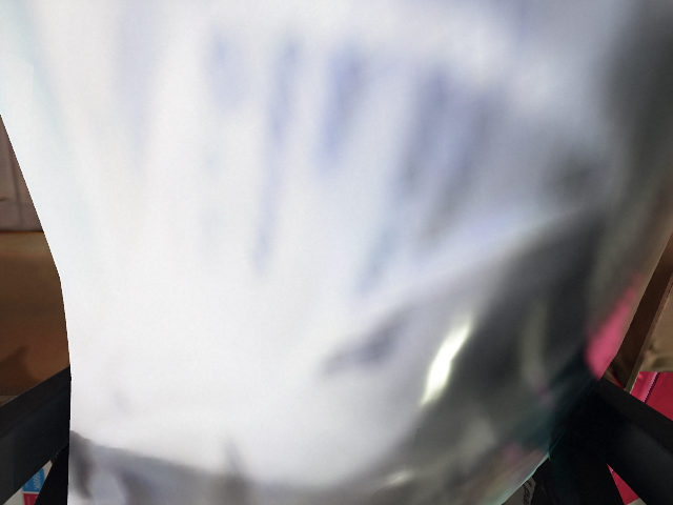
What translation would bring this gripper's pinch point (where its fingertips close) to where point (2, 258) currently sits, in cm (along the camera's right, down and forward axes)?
(-11.9, -2.2, 9.1)

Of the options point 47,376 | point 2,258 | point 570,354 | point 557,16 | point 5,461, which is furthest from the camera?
point 2,258

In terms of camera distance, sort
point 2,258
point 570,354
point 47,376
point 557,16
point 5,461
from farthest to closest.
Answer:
point 2,258 > point 47,376 > point 5,461 > point 570,354 > point 557,16

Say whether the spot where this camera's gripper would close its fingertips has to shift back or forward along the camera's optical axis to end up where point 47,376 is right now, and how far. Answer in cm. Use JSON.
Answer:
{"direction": "forward", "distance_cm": 4.2}

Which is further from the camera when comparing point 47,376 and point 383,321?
point 47,376

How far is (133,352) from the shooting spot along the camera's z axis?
0.065 meters

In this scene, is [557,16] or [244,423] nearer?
[557,16]

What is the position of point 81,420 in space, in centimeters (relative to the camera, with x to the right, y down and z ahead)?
(-3.4, 2.2, 7.7)

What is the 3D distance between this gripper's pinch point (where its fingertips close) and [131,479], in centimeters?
4.7

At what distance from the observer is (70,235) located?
61 millimetres

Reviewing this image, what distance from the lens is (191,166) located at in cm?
4.6

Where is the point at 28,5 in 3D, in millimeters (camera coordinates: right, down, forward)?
(-24, -19, 44)

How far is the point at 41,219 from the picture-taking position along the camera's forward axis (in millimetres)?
64

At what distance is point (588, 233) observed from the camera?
0.135 ft

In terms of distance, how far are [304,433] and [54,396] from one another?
50 mm

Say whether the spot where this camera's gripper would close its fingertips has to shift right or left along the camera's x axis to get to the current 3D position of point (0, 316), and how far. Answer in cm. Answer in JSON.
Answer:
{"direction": "left", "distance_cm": 10.3}

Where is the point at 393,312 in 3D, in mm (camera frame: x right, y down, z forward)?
(5, 5, 46)

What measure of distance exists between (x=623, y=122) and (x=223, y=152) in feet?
0.089

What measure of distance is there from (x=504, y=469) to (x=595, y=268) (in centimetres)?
5.2

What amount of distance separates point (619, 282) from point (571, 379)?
0.065ft

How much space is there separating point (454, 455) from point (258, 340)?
0.029 m

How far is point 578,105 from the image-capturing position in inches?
1.32

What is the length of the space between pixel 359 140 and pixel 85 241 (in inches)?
1.44

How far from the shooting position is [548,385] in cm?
6.2

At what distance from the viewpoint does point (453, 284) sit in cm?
4.3

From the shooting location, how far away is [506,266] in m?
0.042

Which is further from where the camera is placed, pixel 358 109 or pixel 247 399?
pixel 247 399
